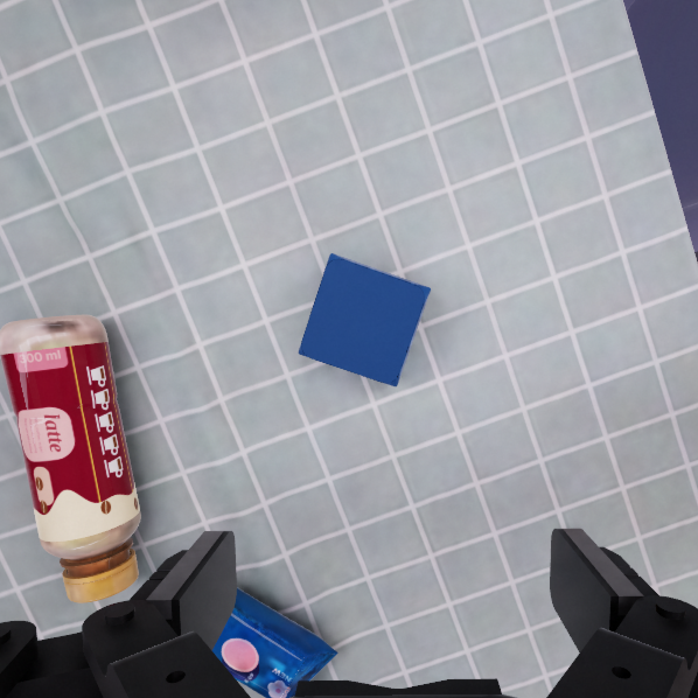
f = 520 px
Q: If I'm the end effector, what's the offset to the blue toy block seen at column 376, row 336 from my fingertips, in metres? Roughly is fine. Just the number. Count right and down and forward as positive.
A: -0.01, -0.06, 0.15
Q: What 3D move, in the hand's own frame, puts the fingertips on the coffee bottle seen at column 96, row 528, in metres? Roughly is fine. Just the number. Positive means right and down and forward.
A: -0.17, 0.06, 0.16
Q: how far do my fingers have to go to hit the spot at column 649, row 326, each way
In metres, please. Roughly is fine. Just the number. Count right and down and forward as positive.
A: 0.17, -0.06, 0.21
